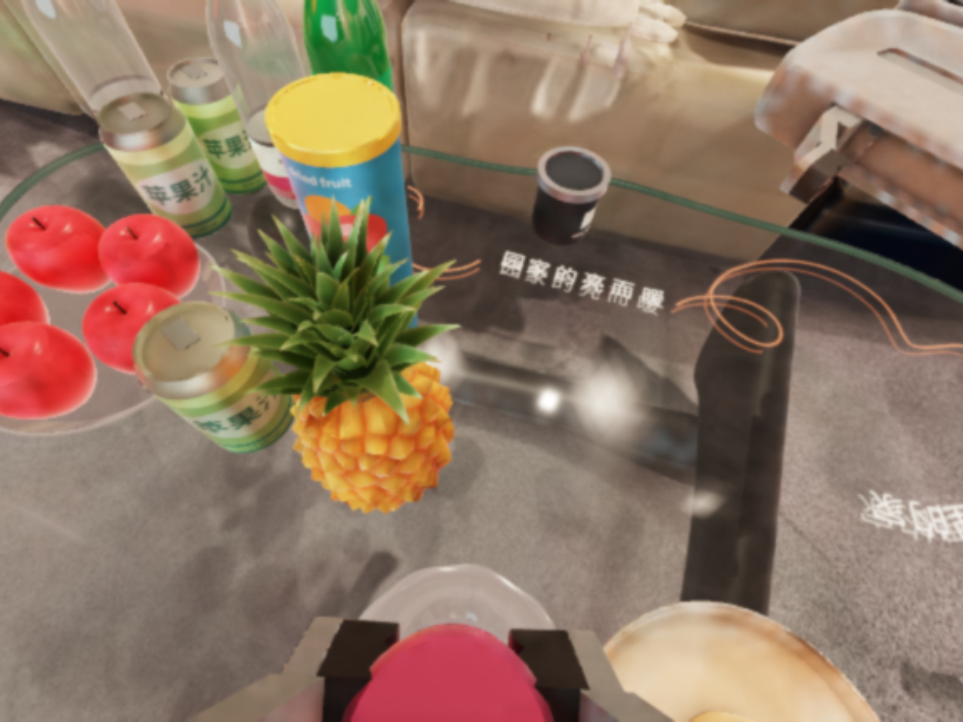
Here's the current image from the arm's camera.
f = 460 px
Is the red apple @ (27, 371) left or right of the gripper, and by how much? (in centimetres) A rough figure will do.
Left by 29 centimetres.
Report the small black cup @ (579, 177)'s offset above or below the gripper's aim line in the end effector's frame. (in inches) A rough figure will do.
Up by 9 inches.
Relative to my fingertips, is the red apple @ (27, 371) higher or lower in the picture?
Higher.
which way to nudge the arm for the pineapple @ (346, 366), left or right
Left.
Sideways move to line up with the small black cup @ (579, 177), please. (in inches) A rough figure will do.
Right by 4 inches.
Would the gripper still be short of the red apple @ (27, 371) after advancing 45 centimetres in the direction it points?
No.
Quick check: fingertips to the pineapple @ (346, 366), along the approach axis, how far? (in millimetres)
121 millimetres.
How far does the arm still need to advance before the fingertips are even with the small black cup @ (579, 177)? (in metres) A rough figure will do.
0.34 metres.
